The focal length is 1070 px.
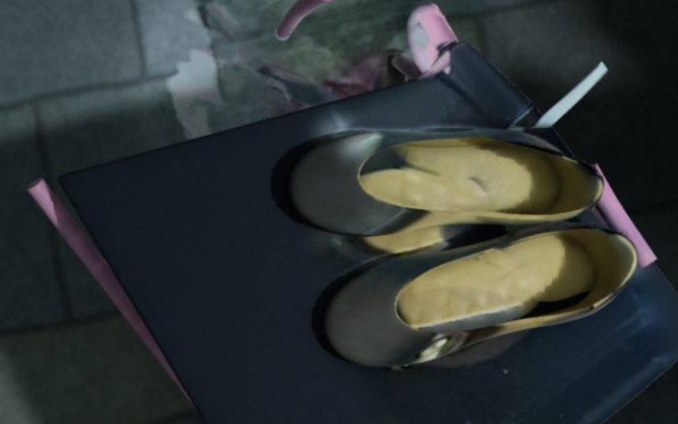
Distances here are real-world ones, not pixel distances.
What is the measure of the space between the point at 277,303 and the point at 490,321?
17.8cm

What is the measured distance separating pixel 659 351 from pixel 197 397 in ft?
1.25

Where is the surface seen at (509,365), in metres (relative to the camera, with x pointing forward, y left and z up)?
(0.871, -0.139, -0.125)

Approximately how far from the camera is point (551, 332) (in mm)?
875

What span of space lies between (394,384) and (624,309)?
0.20m

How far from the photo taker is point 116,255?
909mm

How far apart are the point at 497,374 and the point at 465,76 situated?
0.846 ft

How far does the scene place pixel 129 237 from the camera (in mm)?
912

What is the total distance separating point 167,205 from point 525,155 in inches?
12.09

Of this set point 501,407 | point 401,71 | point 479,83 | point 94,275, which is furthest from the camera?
point 401,71

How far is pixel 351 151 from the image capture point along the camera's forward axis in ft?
2.86

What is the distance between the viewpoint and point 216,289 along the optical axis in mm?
898

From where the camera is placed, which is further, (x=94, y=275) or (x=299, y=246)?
(x=94, y=275)

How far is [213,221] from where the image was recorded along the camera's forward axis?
911mm

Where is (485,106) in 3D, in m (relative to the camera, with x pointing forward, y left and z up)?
(0.922, -0.126, 0.091)

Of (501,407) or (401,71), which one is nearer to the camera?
(501,407)

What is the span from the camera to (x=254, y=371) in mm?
881

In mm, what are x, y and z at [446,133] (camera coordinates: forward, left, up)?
(862, -86, 63)

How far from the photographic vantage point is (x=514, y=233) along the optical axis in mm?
844

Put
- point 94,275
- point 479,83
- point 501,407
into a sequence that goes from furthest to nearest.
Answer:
point 94,275
point 479,83
point 501,407

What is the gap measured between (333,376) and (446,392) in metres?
0.09

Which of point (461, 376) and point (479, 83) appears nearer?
point (461, 376)

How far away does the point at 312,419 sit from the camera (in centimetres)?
87.0
